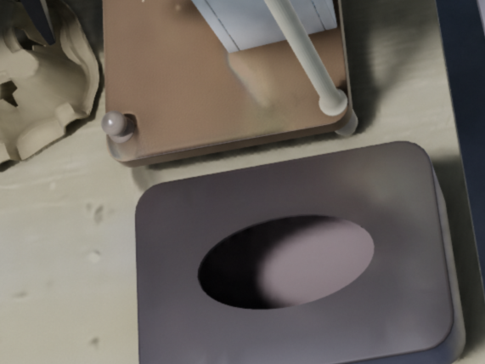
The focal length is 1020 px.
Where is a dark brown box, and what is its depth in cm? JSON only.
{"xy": [212, 272], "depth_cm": 58.6}
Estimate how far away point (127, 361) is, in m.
0.583
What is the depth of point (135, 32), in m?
0.613
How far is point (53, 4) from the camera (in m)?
0.681
